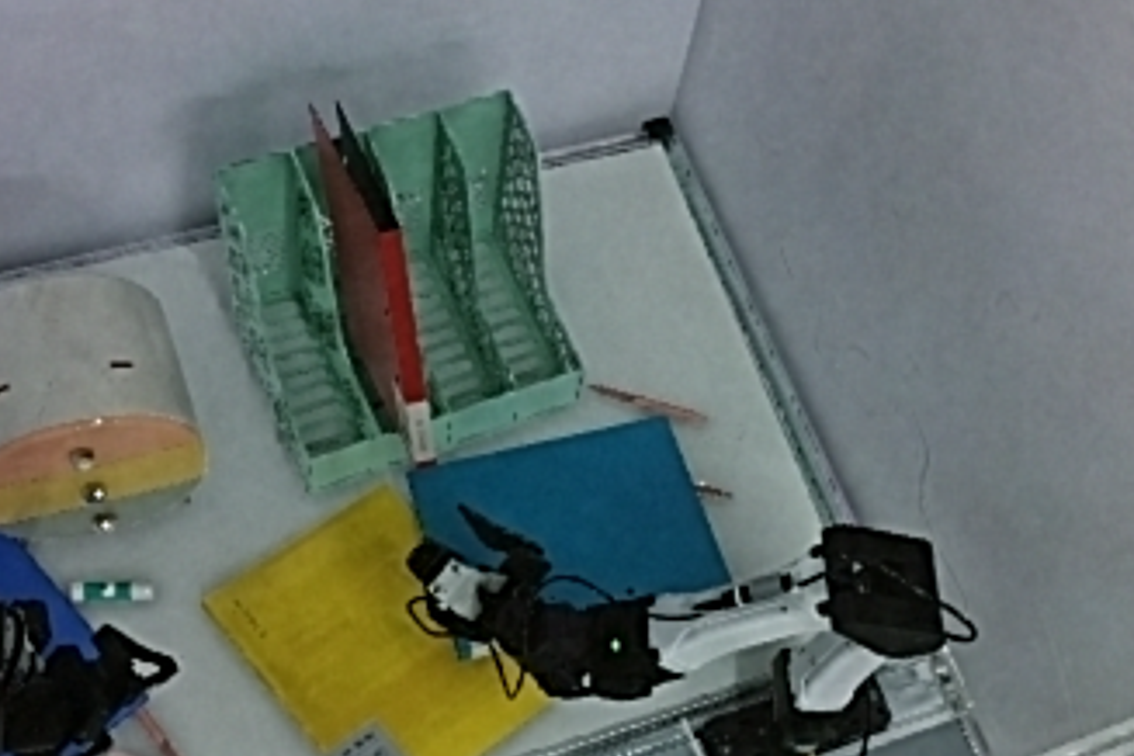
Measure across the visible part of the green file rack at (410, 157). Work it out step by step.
Physical size ≈ 36.4 cm
Opposite edges: (438, 107), (517, 426)
Size in the image = sqrt((517 - 438)^2 + (426 - 107)^2) = 329 px
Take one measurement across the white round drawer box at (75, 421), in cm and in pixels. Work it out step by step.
Physical size ≈ 26.9 cm
Opposite edges: (47, 278), (98, 533)
Size in the image = sqrt((98 - 47)^2 + (533 - 278)^2) = 260 px
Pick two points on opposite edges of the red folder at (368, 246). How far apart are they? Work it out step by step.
Physical size ≈ 34.5 cm
Opposite edges: (345, 114), (403, 443)
Size in the image = sqrt((403 - 345)^2 + (443 - 114)^2) = 334 px
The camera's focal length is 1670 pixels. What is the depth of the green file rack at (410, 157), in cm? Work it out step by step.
Distance from the camera = focal length * physical size / size in the image = 1670 * 36.4 / 329 = 184.8 cm
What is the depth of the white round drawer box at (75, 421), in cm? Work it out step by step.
Distance from the camera = focal length * physical size / size in the image = 1670 * 26.9 / 260 = 172.8 cm
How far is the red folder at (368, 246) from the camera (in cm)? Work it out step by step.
Distance from the camera = focal length * physical size / size in the image = 1670 * 34.5 / 334 = 172.5 cm
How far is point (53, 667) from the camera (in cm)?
133.1
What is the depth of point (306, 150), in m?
1.71
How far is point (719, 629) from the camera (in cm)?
145.3
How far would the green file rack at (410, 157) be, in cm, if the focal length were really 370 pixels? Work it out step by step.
Distance from the camera = focal length * physical size / size in the image = 370 * 36.4 / 329 = 40.9 cm
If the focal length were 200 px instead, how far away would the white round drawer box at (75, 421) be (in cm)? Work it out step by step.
Distance from the camera = focal length * physical size / size in the image = 200 * 26.9 / 260 = 20.7 cm
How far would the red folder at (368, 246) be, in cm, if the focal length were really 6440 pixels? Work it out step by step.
Distance from the camera = focal length * physical size / size in the image = 6440 * 34.5 / 334 = 665.2 cm
